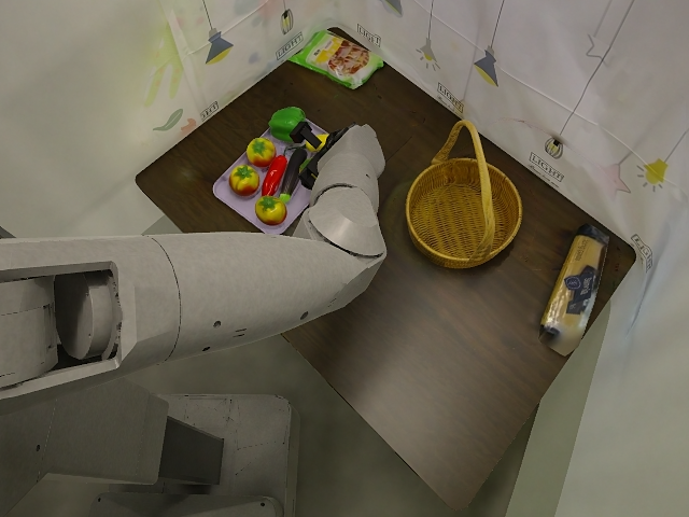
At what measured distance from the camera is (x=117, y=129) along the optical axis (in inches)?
47.95

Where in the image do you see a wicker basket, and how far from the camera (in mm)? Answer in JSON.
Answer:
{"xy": [452, 206], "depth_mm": 1273}

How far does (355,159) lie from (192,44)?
56.5cm

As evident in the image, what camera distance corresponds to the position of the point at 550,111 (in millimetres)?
1119

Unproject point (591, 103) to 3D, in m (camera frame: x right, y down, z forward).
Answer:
(0.465, -0.291, 1.042)

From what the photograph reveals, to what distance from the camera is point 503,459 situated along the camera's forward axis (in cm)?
173.9

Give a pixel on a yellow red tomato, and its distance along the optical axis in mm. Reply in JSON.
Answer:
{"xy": [245, 175], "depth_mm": 1280}

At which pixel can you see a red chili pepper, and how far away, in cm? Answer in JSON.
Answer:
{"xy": [273, 180], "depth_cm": 130.1}

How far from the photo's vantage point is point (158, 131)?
4.310ft

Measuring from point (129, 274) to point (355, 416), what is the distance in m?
1.50

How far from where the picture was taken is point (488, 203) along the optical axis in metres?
0.99

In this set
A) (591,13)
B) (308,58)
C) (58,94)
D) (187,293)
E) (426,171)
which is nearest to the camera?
(187,293)

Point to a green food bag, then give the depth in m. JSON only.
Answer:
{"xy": [324, 59], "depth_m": 1.460}

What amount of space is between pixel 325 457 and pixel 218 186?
95.2 cm

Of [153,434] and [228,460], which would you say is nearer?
[153,434]

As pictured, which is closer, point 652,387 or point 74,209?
point 652,387

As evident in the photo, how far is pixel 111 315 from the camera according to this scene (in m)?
0.42

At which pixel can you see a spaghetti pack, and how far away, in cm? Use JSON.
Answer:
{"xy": [566, 312], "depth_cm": 114.0}

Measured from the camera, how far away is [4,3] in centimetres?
85.6

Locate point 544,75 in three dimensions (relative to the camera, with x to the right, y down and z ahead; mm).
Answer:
(386, -353, 1070)

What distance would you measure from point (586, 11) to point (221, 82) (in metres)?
0.83

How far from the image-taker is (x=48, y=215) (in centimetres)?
123.1
